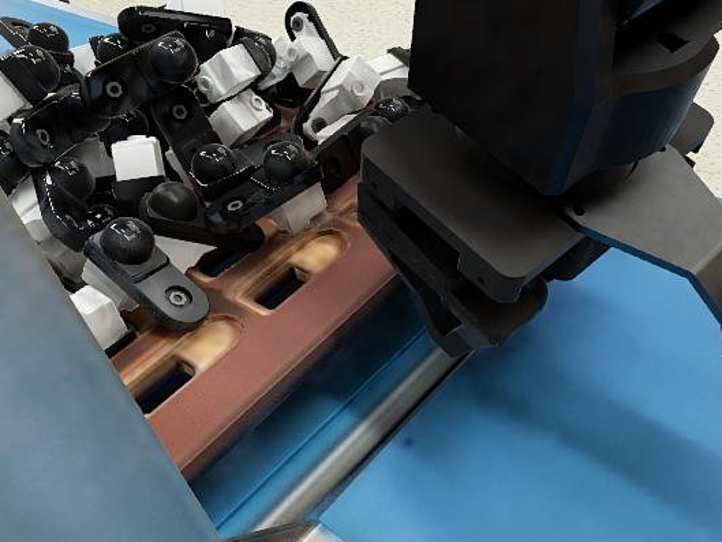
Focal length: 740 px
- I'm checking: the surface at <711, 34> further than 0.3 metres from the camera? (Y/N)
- N
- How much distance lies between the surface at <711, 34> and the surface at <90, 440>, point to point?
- 0.167 metres
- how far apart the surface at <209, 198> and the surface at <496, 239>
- 0.171 metres
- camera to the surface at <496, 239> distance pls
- 0.199 metres
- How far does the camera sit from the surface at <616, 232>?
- 0.198 metres
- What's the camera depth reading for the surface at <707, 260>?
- 0.193 metres
